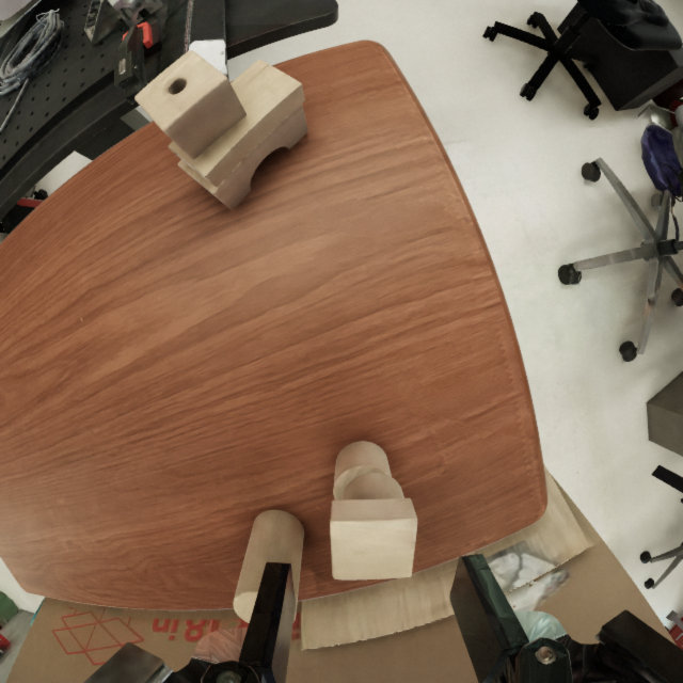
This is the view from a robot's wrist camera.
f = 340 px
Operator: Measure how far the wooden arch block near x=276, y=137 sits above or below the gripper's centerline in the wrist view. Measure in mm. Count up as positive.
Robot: 166
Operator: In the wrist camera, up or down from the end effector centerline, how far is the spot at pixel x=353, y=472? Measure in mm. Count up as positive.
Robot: 8
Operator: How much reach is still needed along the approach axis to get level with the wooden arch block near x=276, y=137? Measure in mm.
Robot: 72
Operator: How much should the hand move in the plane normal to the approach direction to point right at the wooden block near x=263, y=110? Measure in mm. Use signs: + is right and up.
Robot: -44, 168
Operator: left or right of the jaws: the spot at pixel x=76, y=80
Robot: left
